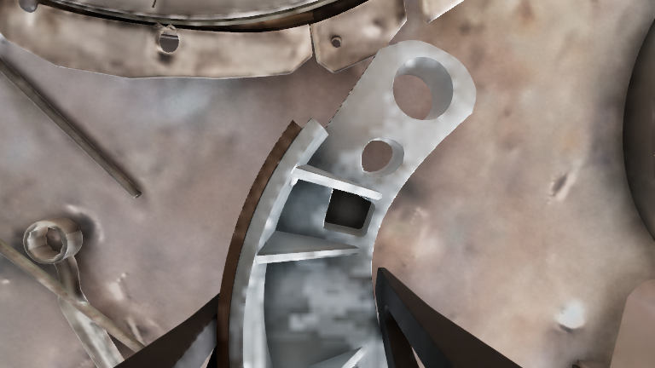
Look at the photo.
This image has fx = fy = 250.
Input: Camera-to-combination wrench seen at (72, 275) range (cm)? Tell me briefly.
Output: It's roughly 14.9 cm from the lens.
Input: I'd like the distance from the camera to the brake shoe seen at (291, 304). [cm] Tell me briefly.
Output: Estimated at 9.7 cm.
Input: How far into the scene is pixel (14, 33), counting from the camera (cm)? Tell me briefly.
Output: About 9.5 cm from the camera.
